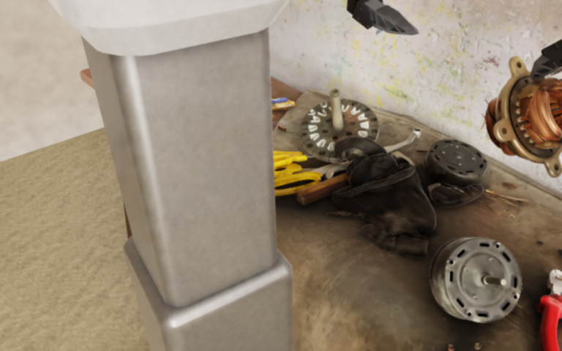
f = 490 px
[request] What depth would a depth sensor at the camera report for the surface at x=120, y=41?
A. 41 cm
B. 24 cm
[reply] B
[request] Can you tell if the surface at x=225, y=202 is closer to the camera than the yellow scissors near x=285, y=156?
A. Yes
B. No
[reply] A
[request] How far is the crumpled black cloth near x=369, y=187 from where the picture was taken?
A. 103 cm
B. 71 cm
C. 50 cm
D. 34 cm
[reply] B
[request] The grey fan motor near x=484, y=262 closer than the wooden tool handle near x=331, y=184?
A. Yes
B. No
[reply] A
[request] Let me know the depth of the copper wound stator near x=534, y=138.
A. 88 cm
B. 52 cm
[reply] B
